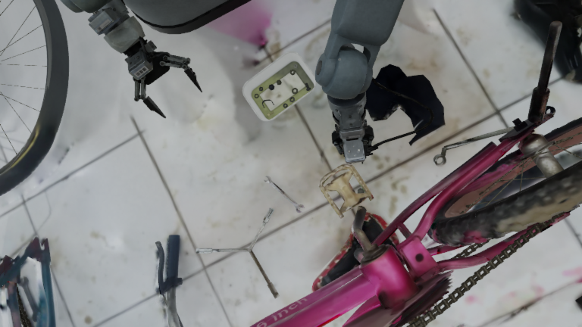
need distance the long ring spanner at (471, 140) to the pink bicycle at (386, 300)
(Unit: centimeters) Tell me briefly.
They're about 59.9 cm apart.
Ranking the pink bicycle at (386, 300) and the long ring spanner at (471, 140) by distance from the camera, which comes out farther? Tell me briefly.
The long ring spanner, by depth.
How far off is the white parts tray at (286, 64) from the silver wrench at (280, 191), in centimeters? Tell me briefly.
Best guess: 35.1 cm.
